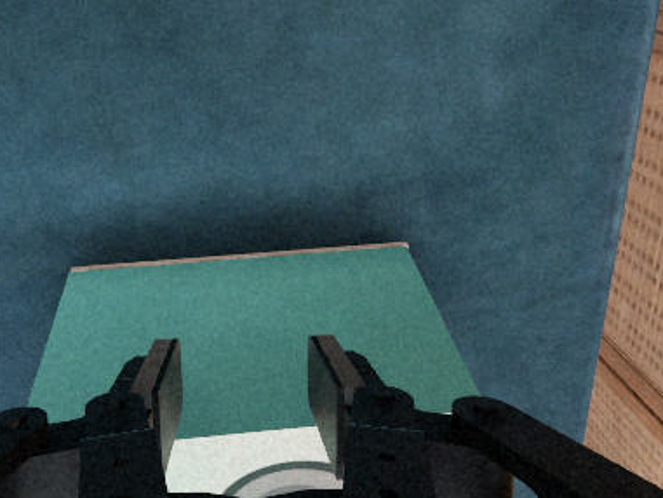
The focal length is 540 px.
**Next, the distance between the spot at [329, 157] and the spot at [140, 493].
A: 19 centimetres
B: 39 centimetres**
A: 19 centimetres

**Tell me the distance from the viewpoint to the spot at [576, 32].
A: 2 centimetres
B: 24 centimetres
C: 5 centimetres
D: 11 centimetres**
B: 24 centimetres

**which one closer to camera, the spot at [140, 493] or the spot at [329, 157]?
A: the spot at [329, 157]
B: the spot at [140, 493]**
B: the spot at [140, 493]

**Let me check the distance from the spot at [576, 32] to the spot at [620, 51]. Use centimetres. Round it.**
2 centimetres.

